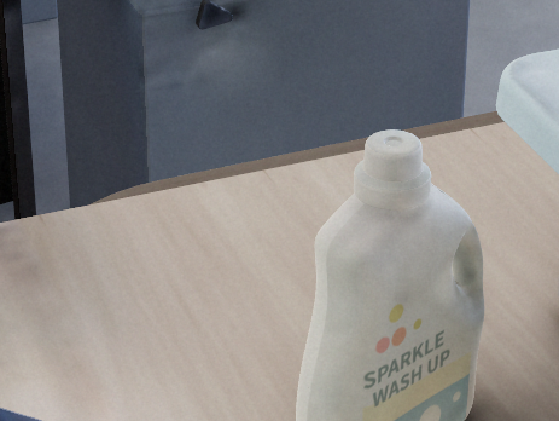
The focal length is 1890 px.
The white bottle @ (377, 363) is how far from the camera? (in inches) Looking through the camera, the white bottle @ (377, 363) is about 19.1 inches away.
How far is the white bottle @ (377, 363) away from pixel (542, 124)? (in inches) From the white bottle @ (377, 363) to pixel (542, 124) it is 3.3 inches.
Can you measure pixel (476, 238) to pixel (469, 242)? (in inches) The actual distance between pixel (476, 238) and pixel (469, 242) is close to 0.1 inches.
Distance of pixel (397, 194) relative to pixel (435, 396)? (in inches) distance from pixel (435, 396) to pixel (397, 194) is roughly 2.7 inches
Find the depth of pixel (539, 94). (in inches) Relative to the camera, pixel (539, 94) sits at a depth of 20.5 inches.
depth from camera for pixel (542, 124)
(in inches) In this image, the depth of pixel (542, 124) is roughly 20.2 inches.
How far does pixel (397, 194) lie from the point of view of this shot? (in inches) The distance from the camera to pixel (397, 194) is 18.5 inches.
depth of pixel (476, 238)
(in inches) The photo places pixel (476, 238) at a depth of 19.9 inches.
